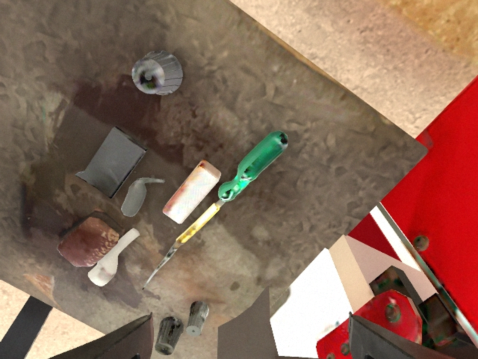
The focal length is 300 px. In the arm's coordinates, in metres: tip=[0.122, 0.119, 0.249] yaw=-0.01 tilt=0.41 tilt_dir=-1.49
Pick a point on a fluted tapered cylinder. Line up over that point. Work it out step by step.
Fluted tapered cylinder: at (151, 78)
Going straight down, the gripper lands at: (234, 114)
Gap right in the image ≈ -0.095 m
Gap up in the image ≈ 0.051 m
Image right, in the arm's axes = (cos(yaw), sin(yaw)) = (cos(-0.01), sin(-0.01)) = (1.000, -0.010)
Image up, in the arm's axes = (-sin(yaw), cos(yaw)) = (0.010, 1.000)
Move = gap right · image right + gap up · image up = -0.095 · (1.000, -0.010) + 0.051 · (0.010, 1.000) = (-0.094, 0.052) m
New position = tip + move = (0.122, 0.119) + (-0.094, 0.052) = (0.028, 0.171) m
Length of the move = √((-0.094)² + 0.052²) = 0.107 m
Already lined up (within 0.02 m)? 0.107 ≥ 0.02, so no
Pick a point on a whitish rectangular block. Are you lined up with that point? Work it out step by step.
Whitish rectangular block: at (181, 199)
Going straight down, the gripper lands at: (234, 114)
Gap right in the image ≈ -0.075 m
Gap up in the image ≈ -0.106 m
Image right, in the arm's axes = (cos(yaw), sin(yaw)) = (cos(-0.01), sin(-0.01)) = (1.000, -0.010)
Image up, in the arm's axes = (-sin(yaw), cos(yaw)) = (0.010, 1.000)
Move = gap right · image right + gap up · image up = -0.075 · (1.000, -0.010) + (-0.106) · (0.010, 1.000) = (-0.076, -0.105) m
New position = tip + move = (0.122, 0.119) + (-0.076, -0.105) = (0.046, 0.014) m
Length of the move = √((-0.076)² + (-0.105)²) = 0.130 m
Lined up (within 0.02 m)? 0.130 ≥ 0.02, so no
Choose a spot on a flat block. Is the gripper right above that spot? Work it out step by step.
Flat block: at (108, 156)
Going straight down, the gripper lands at: (234, 114)
Gap right in the image ≈ -0.175 m
Gap up in the image ≈ -0.059 m
Image right, in the arm's axes = (cos(yaw), sin(yaw)) = (cos(-0.01), sin(-0.01)) = (1.000, -0.010)
Image up, in the arm's axes = (-sin(yaw), cos(yaw)) = (0.010, 1.000)
Move = gap right · image right + gap up · image up = -0.175 · (1.000, -0.010) + (-0.059) · (0.010, 1.000) = (-0.176, -0.057) m
New position = tip + move = (0.122, 0.119) + (-0.176, -0.057) = (-0.054, 0.062) m
Length of the move = √((-0.176)² + (-0.057)²) = 0.185 m
Lined up (within 0.02 m)? 0.185 ≥ 0.02, so no
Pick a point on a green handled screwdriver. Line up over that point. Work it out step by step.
Green handled screwdriver: at (250, 161)
Going straight down, the gripper lands at: (234, 114)
Gap right in the image ≈ 0.018 m
Gap up in the image ≈ -0.046 m
Image right, in the arm's axes = (cos(yaw), sin(yaw)) = (cos(-0.01), sin(-0.01)) = (1.000, -0.010)
Image up, in the arm's axes = (-sin(yaw), cos(yaw)) = (0.010, 1.000)
Move = gap right · image right + gap up · image up = 0.018 · (1.000, -0.010) + (-0.046) · (0.010, 1.000) = (0.018, -0.046) m
New position = tip + move = (0.122, 0.119) + (0.018, -0.046) = (0.140, 0.073) m
Length of the move = √(0.018² + (-0.046)²) = 0.049 m
Already lined up (within 0.02 m)? 0.049 ≥ 0.02, so no
